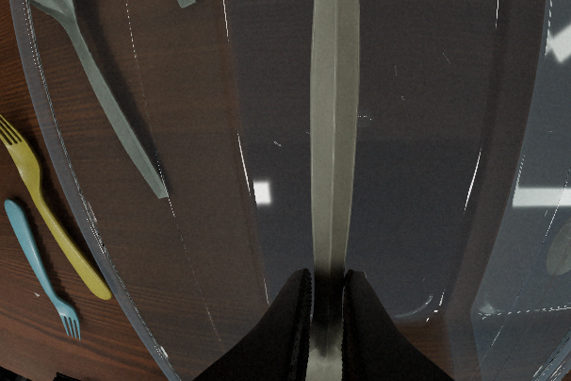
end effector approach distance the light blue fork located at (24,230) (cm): 8
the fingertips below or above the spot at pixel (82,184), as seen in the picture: below
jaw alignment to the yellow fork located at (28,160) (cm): left: 19, up: 0
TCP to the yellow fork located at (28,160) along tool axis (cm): 8
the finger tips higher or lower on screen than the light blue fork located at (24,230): lower
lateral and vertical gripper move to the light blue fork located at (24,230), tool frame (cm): left: 22, down: 6
